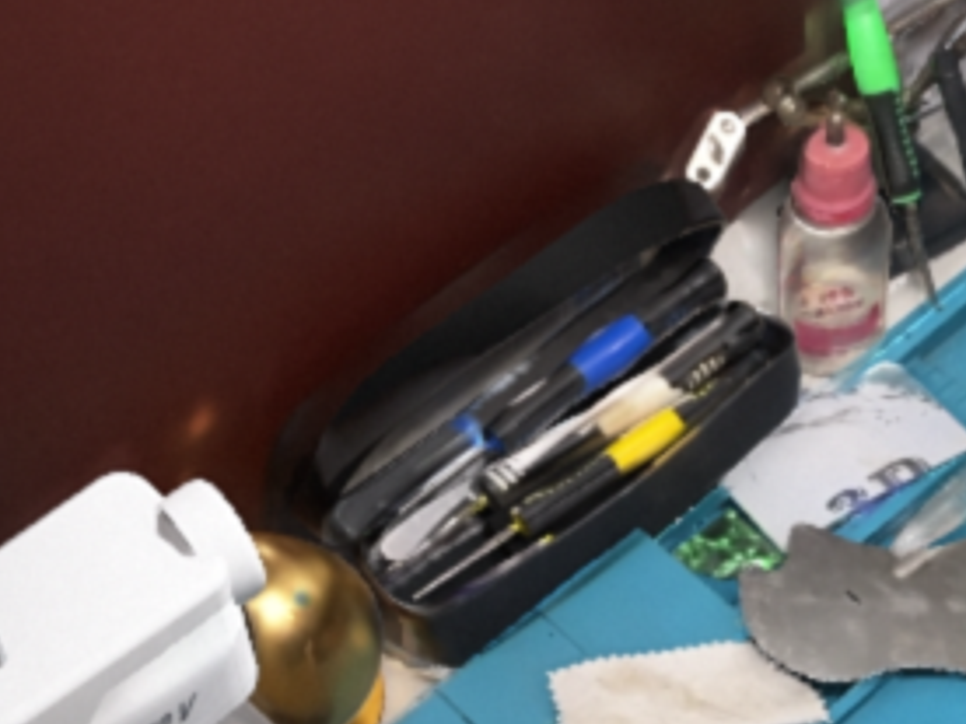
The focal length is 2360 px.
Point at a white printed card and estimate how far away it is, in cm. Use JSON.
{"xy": [901, 442], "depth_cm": 72.3}
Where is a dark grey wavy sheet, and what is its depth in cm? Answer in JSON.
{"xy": [960, 610], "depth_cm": 68.9}
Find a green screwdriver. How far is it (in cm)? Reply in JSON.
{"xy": [873, 82], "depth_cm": 72.5}
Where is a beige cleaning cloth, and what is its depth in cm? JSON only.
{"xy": [677, 694], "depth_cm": 67.6}
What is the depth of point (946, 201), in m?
0.783
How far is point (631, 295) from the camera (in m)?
0.768
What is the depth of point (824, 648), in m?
0.683
